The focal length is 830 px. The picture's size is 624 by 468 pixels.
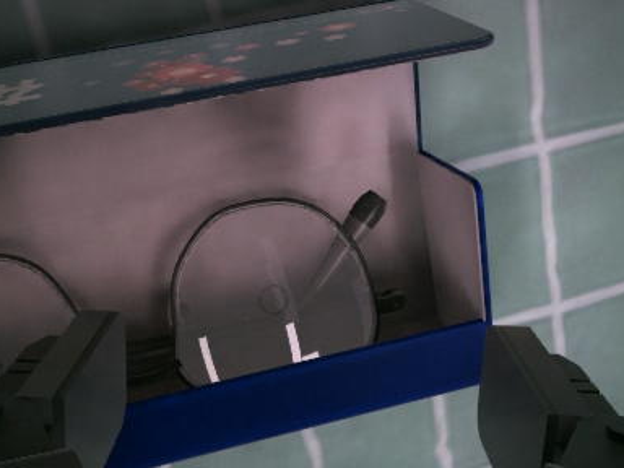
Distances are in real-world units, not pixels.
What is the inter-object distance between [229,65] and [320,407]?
8.3 centimetres

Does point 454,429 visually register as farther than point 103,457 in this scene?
Yes

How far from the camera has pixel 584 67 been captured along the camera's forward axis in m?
0.22

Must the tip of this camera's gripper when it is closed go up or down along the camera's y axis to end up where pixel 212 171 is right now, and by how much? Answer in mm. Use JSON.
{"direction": "up", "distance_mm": 40}

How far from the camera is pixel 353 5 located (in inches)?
7.89

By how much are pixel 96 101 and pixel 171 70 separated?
0.02 meters

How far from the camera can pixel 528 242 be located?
23.1 centimetres

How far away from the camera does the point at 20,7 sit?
7.32 inches

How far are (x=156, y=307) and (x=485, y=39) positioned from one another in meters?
0.11

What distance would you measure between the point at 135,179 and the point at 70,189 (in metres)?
0.01

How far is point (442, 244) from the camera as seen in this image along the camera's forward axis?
0.690ft

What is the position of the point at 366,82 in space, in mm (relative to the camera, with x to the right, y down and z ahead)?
(13, -37, 201)

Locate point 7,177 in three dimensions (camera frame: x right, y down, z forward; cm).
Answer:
(-7.0, -1.3, 19.2)

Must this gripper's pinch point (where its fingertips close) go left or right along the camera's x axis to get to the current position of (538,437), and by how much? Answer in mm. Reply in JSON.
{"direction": "right", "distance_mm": 33}

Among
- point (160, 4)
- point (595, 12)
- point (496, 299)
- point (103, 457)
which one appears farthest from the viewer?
point (496, 299)

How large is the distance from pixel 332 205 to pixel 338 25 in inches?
2.04

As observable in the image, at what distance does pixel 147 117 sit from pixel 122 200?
0.86 inches

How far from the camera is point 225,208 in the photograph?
0.667 ft

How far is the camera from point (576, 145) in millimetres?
225

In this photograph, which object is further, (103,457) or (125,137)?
(125,137)

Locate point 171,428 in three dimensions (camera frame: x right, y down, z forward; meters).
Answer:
(-0.031, 0.043, 0.186)

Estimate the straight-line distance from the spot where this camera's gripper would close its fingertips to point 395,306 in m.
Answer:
0.06

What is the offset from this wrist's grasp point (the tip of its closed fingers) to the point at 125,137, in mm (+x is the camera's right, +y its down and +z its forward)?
(-42, -47, 45)

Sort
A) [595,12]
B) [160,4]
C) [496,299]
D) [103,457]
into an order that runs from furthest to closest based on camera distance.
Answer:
1. [496,299]
2. [595,12]
3. [160,4]
4. [103,457]

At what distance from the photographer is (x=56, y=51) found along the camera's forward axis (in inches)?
7.50

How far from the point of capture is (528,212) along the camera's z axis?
0.747 ft

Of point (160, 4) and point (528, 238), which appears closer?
point (160, 4)
